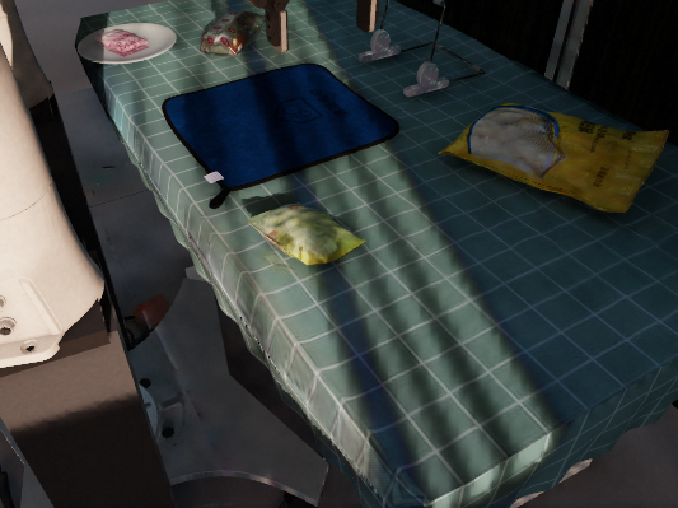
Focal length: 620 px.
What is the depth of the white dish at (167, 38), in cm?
121.4
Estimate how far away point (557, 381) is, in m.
0.573
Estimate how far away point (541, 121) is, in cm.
82.2
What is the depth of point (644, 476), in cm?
120.5
